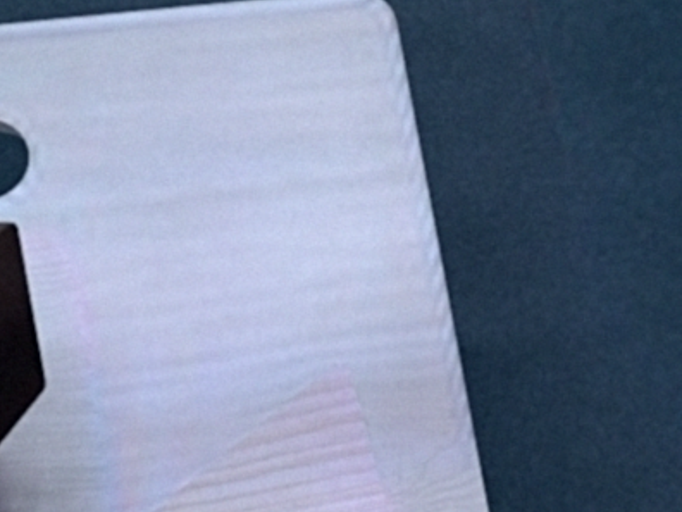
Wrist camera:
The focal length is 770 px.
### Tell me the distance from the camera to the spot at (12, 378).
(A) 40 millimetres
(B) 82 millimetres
B

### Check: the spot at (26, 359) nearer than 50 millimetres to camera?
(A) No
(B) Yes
A

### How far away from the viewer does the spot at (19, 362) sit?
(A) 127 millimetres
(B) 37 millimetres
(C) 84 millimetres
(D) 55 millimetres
C

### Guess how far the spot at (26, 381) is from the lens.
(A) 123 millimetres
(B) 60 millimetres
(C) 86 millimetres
C

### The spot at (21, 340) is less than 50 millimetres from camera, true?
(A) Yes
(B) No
B

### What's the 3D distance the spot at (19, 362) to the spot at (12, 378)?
2 millimetres

